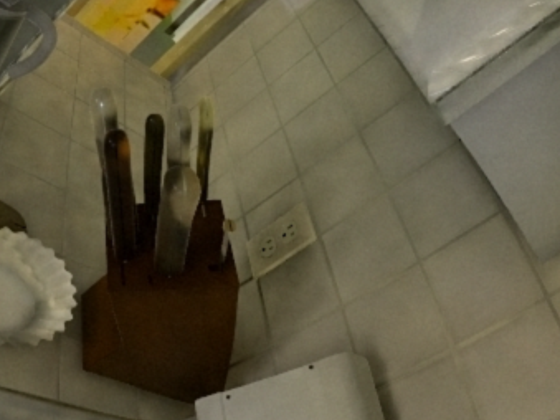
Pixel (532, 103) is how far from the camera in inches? 12.3
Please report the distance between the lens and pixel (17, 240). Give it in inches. 20.7
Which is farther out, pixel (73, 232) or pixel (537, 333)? pixel (73, 232)
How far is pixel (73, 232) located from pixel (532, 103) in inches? 22.0
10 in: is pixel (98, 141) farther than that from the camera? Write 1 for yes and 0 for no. 1
